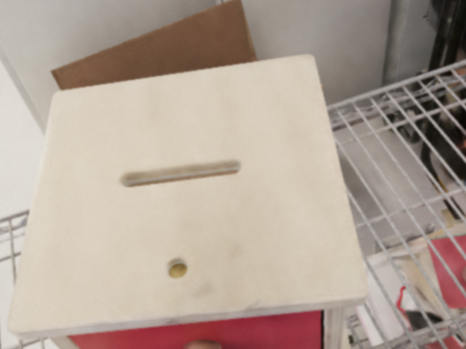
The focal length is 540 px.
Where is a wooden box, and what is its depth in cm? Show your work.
Position in the image: (177, 232)
Opposite edges: (18, 266), (352, 216)
Size in the image = √((352 − 18)² + (266 − 216)²) = 338 px
Physical size ≈ 14.9 cm
Distance = focal length × physical size / size in the image = 540 × 14.9 / 338 = 23.8 cm
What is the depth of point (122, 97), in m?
0.303
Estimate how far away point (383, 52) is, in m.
1.427
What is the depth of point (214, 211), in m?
0.246
